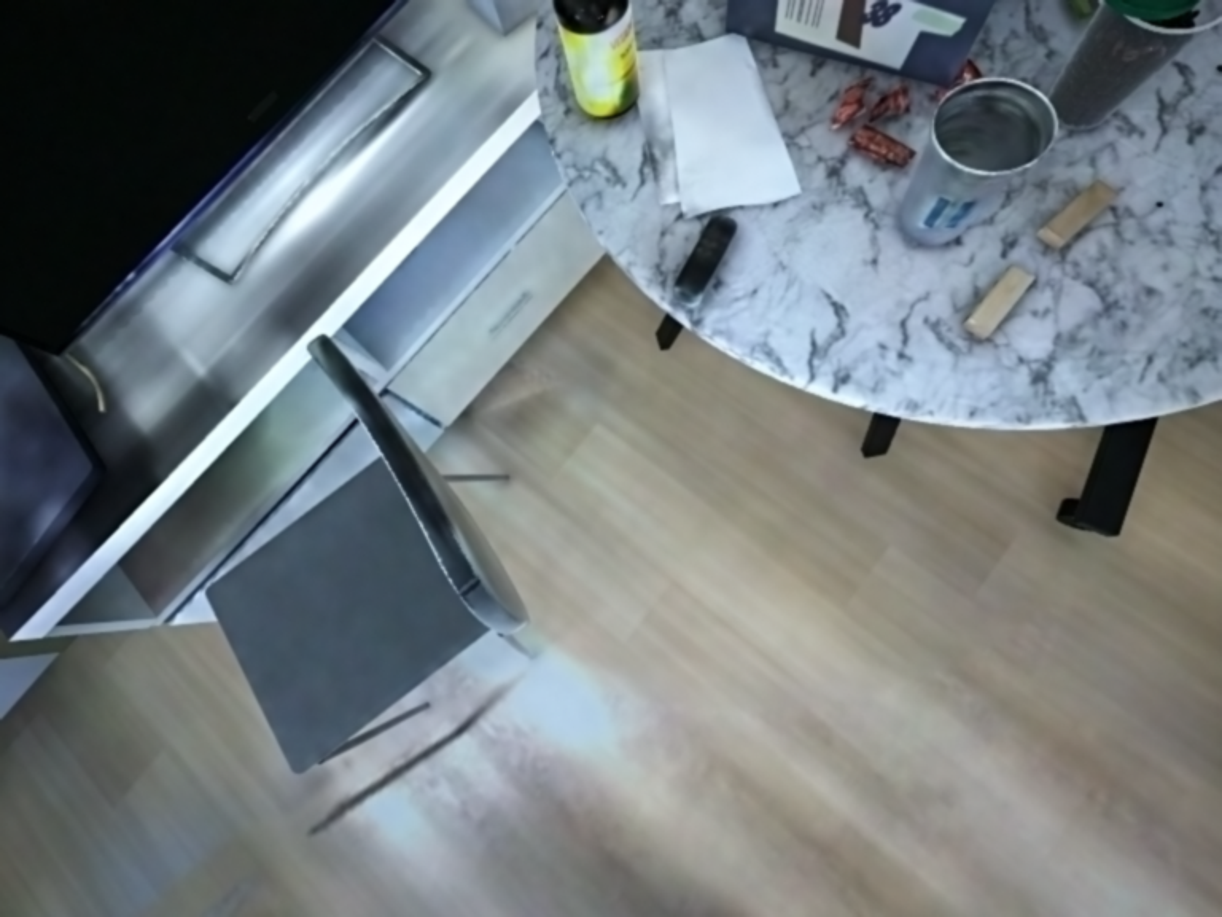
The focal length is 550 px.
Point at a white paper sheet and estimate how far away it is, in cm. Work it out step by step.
Pixel: (718, 155)
Opposite edges: (674, 132), (773, 114)
Span in the image = √((773 - 674)² + (132 - 114)²) = 101 px
Real span ≈ 11.4 cm
Distance from the camera = focal length · real span / span in the image = 550 · 11.4 / 101 = 62.1 cm
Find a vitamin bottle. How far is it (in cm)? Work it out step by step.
Pixel: (586, 39)
Opposite edges: (568, 61), (636, 52)
Span in the image = √((636 - 568)² + (61 - 52)²) = 69 px
Real span ≈ 7.5 cm
Distance from the camera = focal length · real span / span in the image = 550 · 7.5 / 69 = 59.8 cm
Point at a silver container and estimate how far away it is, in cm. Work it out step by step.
Pixel: (988, 136)
Opposite edges: (931, 118), (999, 192)
Span in the image = √((999 - 931)² + (192 - 118)²) = 100 px
Real span ≈ 9.2 cm
Distance from the camera = focal length · real span / span in the image = 550 · 9.2 / 100 = 50.6 cm
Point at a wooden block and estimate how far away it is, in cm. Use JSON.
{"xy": [1084, 210], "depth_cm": 54.5}
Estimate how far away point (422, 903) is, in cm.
118.5
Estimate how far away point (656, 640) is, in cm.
123.7
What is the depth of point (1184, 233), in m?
0.542
